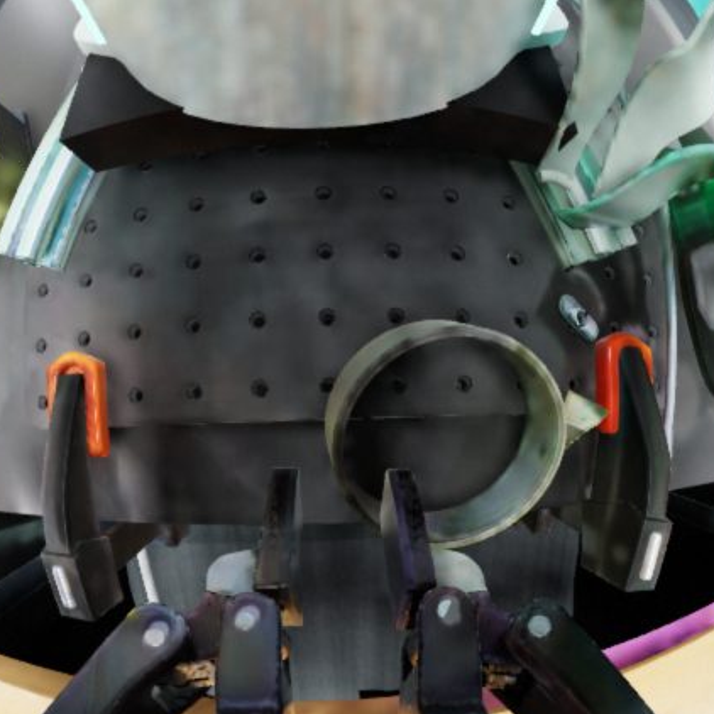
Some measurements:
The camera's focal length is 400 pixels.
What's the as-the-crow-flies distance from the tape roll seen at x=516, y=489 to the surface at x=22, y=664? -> approx. 32.4 centimeters
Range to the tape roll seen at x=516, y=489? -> approx. 14.1 centimeters
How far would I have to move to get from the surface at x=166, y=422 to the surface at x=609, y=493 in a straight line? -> approx. 18.4 centimeters
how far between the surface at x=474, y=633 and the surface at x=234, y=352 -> approx. 12.0 centimeters
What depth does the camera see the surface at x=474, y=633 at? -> approx. 5.9 centimeters
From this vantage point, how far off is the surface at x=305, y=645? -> approx. 94.0 centimeters
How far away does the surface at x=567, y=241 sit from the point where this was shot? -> approx. 14.9 centimeters
